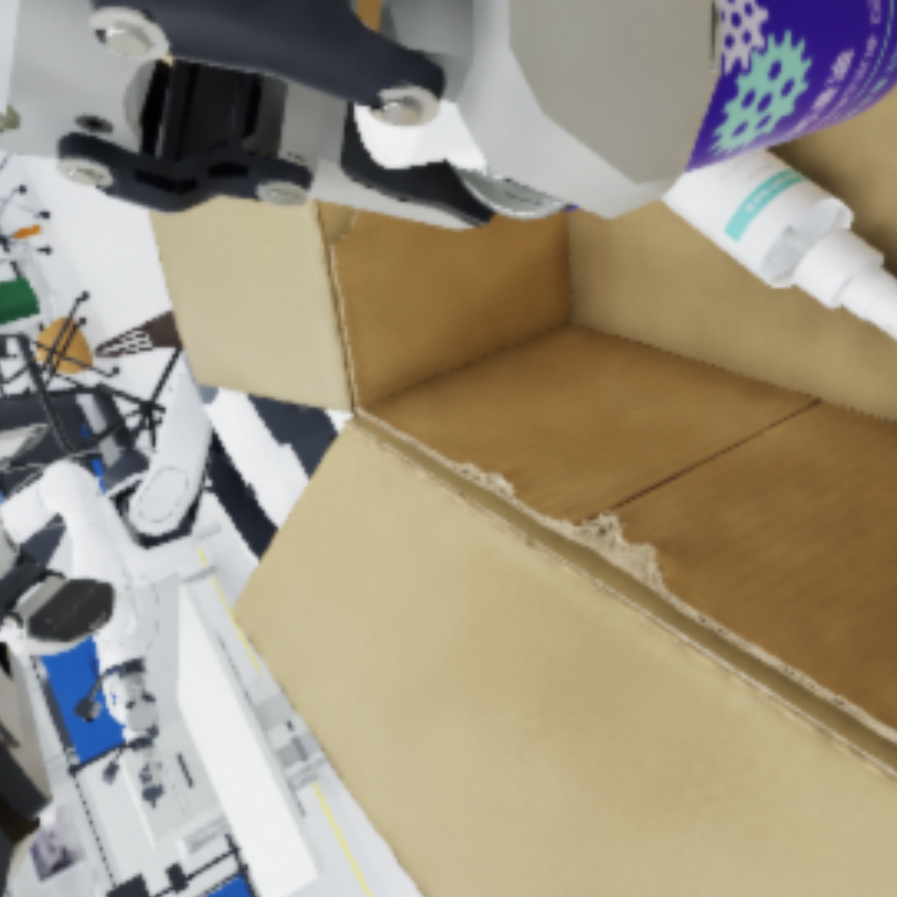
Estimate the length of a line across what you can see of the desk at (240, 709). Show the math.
True size ≈ 58.2 cm
Endpoints: (185, 583), (314, 876)
Apparent size = √((314 - 185)² + (876 - 583)²) = 320 px
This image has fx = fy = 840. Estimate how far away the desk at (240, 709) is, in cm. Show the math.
Depth = focal length · true size / apparent size = 840 · 58.2 / 320 = 152.8 cm
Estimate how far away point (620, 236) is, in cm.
44.5
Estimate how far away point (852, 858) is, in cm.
21.1
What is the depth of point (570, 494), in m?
0.335
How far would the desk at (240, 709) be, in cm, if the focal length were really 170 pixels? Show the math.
Depth = focal length · true size / apparent size = 170 · 58.2 / 320 = 30.9 cm
